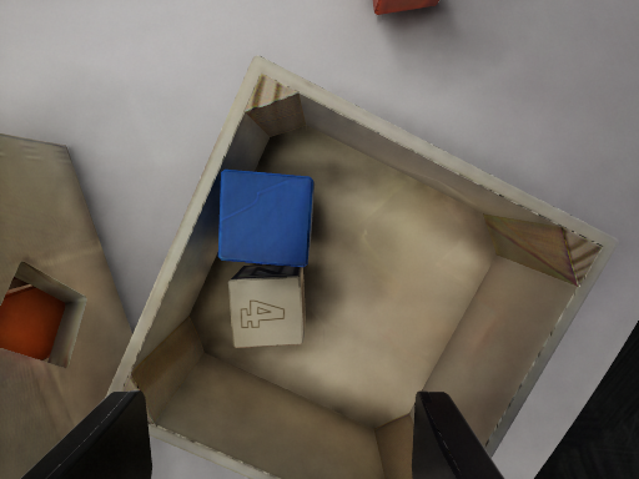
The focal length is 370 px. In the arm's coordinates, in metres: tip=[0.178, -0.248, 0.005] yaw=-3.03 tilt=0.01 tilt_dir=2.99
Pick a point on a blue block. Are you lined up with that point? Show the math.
Blue block: pixel (253, 233)
Spot straight below the gripper: (298, 314)
Gap right in the image ≈ -0.012 m
Gap up in the image ≈ 0.037 m
Image right, in the arm's axes = (cos(yaw), sin(yaw)) = (cos(-3.03), sin(-3.03)) = (-0.994, -0.111)
Image up, in the arm's axes = (-sin(yaw), cos(yaw)) = (0.111, -0.994)
Move = gap right × image right + gap up × image up = -0.012 × (-0.994, -0.111) + 0.037 × (0.111, -0.994) = (0.016, -0.035) m
New position = tip + move = (0.178, -0.248) + (0.016, -0.035) = (0.194, -0.283) m
Length of the move = √(0.016² + (-0.035)²) = 0.038 m
Lined up (within 0.02 m)? 0.038 ≥ 0.02, so no
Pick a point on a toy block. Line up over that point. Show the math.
Toy block: pixel (260, 317)
Spot straight below the gripper: (298, 314)
Gap right in the image ≈ -0.016 m
Gap up in the image ≈ -0.001 m
Image right, in the arm's axes = (cos(yaw), sin(yaw)) = (cos(-3.03), sin(-3.03)) = (-0.994, -0.111)
Image up, in the arm's axes = (-sin(yaw), cos(yaw)) = (0.111, -0.994)
Move = gap right × image right + gap up × image up = -0.016 × (-0.994, -0.111) + (-0.001) × (0.111, -0.994) = (0.016, 0.003) m
New position = tip + move = (0.178, -0.248) + (0.016, 0.003) = (0.194, -0.245) m
Length of the move = √(0.016² + 0.003²) = 0.016 m
Already lined up (within 0.02 m)? 0.016 < 0.02, so yes
